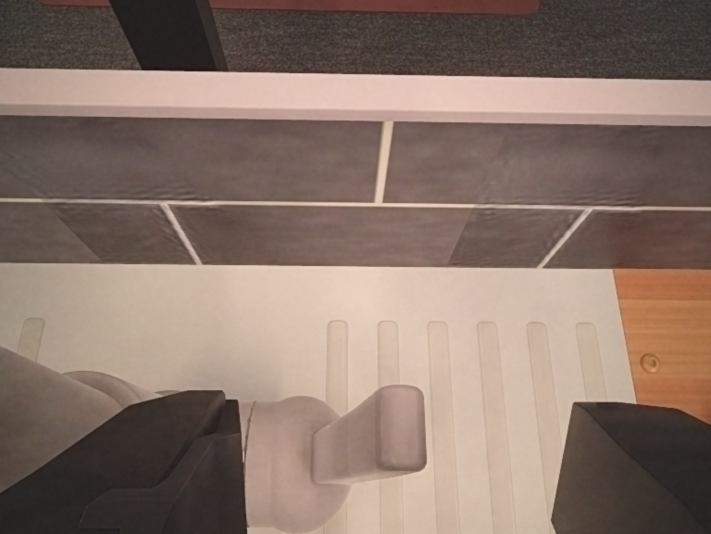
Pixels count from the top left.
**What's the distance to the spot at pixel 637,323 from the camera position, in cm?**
20.8 cm

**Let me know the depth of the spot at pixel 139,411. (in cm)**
6.4 cm

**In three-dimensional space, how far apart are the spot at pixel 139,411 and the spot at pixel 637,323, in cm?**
19.2 cm

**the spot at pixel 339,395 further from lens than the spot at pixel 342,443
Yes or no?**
Yes

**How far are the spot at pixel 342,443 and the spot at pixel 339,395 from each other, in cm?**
9.3 cm

